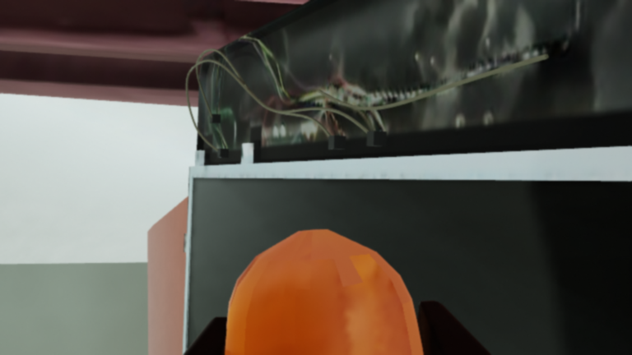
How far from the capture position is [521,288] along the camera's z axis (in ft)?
0.693

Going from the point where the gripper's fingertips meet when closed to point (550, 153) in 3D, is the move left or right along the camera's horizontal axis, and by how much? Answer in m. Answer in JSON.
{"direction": "right", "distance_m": 0.063}

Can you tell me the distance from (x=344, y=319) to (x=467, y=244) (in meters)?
0.153

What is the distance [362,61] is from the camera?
325 mm

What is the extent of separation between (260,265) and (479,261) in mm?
146

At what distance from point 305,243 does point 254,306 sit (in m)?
0.011

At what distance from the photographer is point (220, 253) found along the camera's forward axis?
1.552ft

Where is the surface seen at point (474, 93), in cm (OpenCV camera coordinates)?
(5.4, -2.9, 25.0)

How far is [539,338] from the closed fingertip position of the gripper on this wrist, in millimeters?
111

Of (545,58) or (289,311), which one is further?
(545,58)

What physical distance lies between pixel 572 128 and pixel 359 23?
0.471 ft

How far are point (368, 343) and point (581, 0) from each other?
0.498 feet

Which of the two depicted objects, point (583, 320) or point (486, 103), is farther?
point (486, 103)

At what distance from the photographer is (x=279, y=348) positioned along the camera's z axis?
3.59 inches

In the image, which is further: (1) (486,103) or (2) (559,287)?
(1) (486,103)

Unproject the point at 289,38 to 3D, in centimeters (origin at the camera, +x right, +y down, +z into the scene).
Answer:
(-1.5, -7.7, 40.4)

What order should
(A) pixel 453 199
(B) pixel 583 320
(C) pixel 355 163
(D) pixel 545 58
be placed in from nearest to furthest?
(B) pixel 583 320 < (D) pixel 545 58 < (A) pixel 453 199 < (C) pixel 355 163

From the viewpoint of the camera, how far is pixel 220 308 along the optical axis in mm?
469

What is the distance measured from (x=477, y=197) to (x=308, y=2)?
0.586ft

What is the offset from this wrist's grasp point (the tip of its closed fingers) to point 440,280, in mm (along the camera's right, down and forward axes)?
(41, 10, 135)

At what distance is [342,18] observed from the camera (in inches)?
13.56

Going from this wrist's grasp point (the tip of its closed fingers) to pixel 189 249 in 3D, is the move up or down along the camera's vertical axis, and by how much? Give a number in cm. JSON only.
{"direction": "down", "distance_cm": 2.8}

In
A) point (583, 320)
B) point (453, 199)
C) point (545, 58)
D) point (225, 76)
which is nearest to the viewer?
point (583, 320)

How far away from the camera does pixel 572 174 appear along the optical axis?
0.194 metres

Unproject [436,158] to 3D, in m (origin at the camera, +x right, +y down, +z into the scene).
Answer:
(0.042, -0.007, 0.252)

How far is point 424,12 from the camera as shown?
0.920ft

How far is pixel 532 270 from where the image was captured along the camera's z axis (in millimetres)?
207
